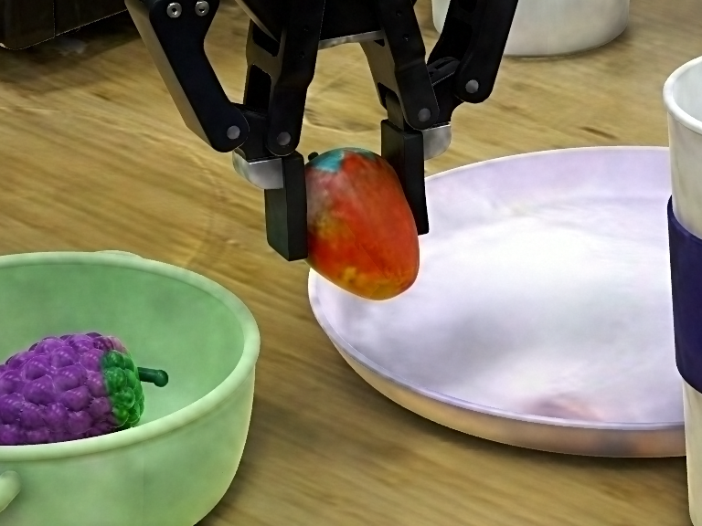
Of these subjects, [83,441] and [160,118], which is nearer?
[83,441]

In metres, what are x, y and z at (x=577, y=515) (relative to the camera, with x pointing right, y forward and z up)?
(0.078, 1.161, -0.088)

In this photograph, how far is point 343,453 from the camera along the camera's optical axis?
47.50 inches

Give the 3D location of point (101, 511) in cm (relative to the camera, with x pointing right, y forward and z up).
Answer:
(-8.3, 112.0, -8.3)

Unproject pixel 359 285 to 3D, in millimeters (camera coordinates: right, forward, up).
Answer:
(3, 1134, -8)

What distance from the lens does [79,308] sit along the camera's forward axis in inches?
48.95

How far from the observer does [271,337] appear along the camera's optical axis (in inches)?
50.87

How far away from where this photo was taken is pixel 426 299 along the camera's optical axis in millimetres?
1311

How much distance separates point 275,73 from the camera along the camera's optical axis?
1.108 meters

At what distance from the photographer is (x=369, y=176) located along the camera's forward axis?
3.709 ft

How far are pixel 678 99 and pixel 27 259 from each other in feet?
0.880

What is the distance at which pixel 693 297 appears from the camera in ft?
3.594

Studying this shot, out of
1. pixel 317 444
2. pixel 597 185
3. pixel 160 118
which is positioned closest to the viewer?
pixel 317 444

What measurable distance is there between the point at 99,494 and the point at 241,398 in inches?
2.62

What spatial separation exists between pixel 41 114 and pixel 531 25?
0.227 metres

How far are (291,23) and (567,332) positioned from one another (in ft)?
0.768

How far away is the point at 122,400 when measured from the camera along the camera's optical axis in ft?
3.881

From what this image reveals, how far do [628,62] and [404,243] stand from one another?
16.69 inches

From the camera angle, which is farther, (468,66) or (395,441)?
(395,441)

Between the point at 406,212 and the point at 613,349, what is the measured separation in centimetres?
16.0

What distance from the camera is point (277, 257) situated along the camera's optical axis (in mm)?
1357

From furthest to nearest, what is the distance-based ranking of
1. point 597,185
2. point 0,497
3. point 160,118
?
1. point 160,118
2. point 597,185
3. point 0,497

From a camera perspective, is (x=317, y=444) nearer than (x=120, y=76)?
Yes
